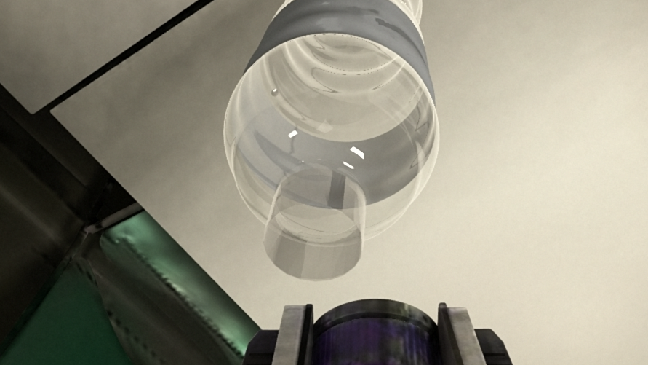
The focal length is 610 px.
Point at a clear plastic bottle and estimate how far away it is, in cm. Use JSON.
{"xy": [318, 157], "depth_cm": 17.4}
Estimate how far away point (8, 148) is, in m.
0.925
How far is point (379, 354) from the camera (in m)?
0.126
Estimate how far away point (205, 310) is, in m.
0.933
